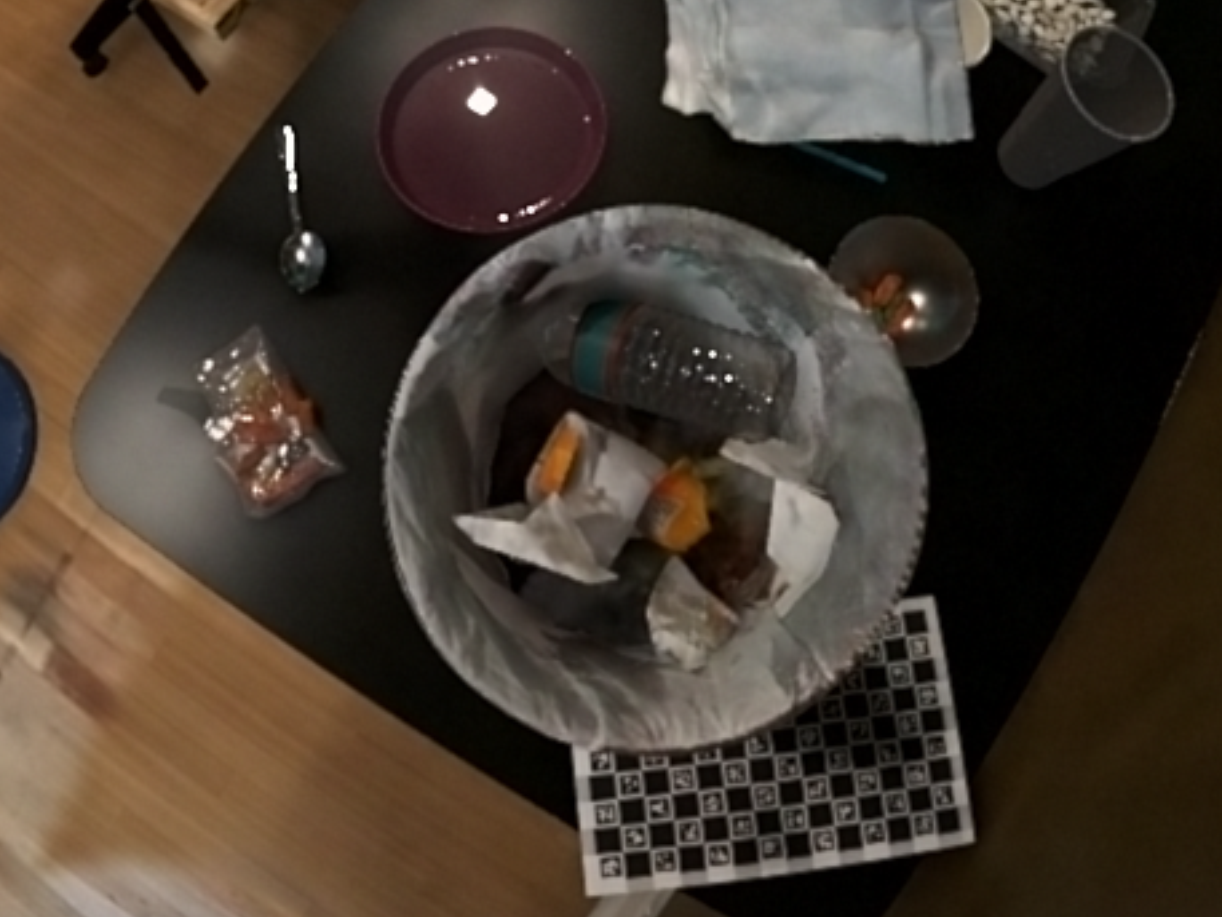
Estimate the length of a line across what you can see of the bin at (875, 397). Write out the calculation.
True size: about 27.9 cm
Edges: (532, 726), (776, 238)
Size in pixels = sqrt((776 - 532)^2 + (726 - 238)^2) = 546 px
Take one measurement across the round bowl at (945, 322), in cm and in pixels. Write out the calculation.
True size: about 12.1 cm
Edges: (865, 222), (960, 344)
Size in pixels = sqrt((960 - 865)^2 + (344 - 222)^2) = 155 px
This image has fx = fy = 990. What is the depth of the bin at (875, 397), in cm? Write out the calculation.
Depth = focal length * true size / size in pixels = 990 * 27.9 / 546 = 50.6 cm
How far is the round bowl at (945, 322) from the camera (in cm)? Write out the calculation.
Depth = focal length * true size / size in pixels = 990 * 12.1 / 155 = 77.3 cm
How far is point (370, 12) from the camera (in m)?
0.783
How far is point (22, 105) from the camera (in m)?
1.494
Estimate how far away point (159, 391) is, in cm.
75.5
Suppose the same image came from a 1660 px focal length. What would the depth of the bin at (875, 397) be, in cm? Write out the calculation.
Depth = focal length * true size / size in pixels = 1660 * 27.9 / 546 = 84.8 cm
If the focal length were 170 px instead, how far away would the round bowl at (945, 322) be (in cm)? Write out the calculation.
Depth = focal length * true size / size in pixels = 170 * 12.1 / 155 = 13.3 cm
